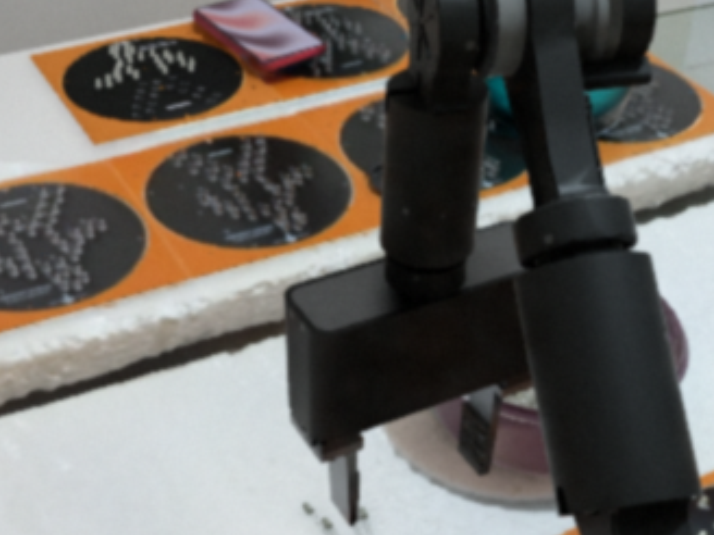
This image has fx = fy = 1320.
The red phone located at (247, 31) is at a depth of 55.4 in.
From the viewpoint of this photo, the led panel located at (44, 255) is 43.2 in away.
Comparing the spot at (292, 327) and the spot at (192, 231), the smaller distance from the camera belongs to the spot at (292, 327).
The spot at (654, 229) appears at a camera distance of 47.4 in.
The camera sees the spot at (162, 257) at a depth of 43.3 in.
